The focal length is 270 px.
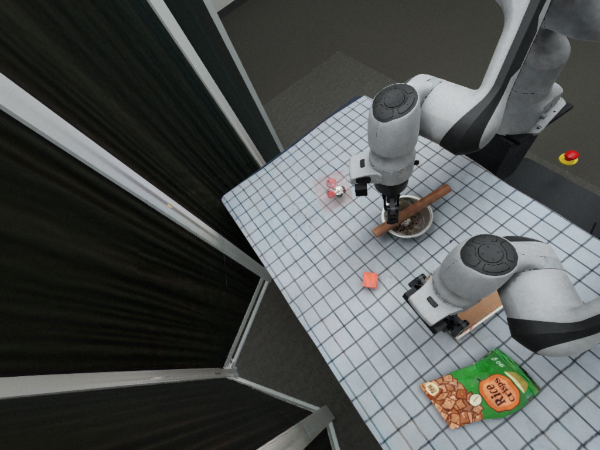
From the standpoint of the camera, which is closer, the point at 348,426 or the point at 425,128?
the point at 425,128

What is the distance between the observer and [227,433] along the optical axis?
701 millimetres

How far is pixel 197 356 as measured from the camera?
1.17 metres

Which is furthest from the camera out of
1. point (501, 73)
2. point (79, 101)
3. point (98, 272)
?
point (98, 272)

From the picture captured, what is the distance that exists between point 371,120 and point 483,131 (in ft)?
0.57

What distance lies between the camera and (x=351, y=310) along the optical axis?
0.74 meters

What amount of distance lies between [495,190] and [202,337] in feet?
4.01

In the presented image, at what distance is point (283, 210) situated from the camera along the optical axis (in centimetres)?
96.0

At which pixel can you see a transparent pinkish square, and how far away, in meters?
(334,193), 0.832 meters

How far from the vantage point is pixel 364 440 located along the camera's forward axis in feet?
3.79

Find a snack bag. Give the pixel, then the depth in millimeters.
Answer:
[466,401], 567 millimeters

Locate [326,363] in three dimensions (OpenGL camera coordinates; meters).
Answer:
(0.130, -0.690, -1.332)

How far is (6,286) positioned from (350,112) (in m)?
1.13

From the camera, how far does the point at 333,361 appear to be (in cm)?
69.8

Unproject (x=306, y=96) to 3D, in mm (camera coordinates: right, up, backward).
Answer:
(53, 1103, -2295)

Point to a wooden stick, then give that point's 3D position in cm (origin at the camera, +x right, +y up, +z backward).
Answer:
(422, 204), at (33.9, 5.8, -74.3)

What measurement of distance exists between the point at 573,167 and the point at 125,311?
214.0cm

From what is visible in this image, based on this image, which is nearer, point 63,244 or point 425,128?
point 425,128

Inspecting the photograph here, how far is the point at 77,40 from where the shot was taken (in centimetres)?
60.2

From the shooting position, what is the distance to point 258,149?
4.459ft
